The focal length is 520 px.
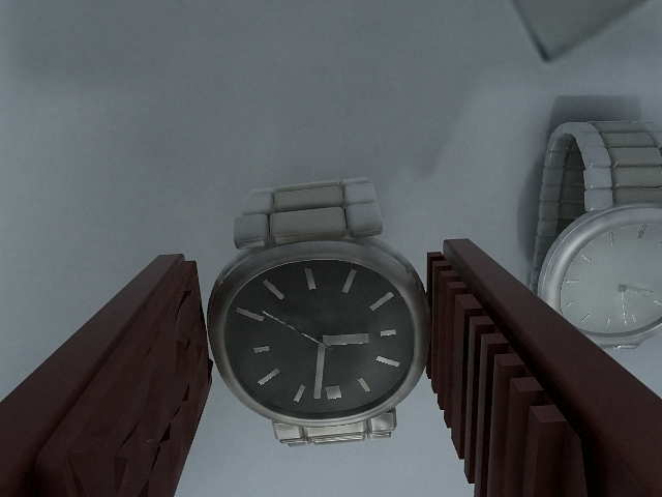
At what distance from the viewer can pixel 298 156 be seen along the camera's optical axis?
0.129 meters

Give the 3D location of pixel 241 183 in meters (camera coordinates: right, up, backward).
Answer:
(-0.023, 0.016, -0.131)

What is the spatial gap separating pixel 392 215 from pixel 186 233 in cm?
5.3

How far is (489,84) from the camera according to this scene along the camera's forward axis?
125 mm

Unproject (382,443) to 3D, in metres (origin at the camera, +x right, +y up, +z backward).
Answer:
(0.015, -0.058, -0.156)

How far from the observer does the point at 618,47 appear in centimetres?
12.3

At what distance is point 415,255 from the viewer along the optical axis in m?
0.138

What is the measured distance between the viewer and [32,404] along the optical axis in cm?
4.1

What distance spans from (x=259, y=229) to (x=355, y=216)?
1.3 cm

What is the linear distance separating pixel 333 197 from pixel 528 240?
3.26 inches

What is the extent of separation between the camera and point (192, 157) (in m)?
0.128

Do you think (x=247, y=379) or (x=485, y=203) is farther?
(x=485, y=203)

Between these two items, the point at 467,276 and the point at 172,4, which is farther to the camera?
the point at 172,4

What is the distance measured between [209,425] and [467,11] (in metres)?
0.130

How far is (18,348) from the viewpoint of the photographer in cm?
14.3

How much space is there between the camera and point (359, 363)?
80mm

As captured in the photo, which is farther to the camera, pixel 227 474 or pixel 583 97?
pixel 227 474
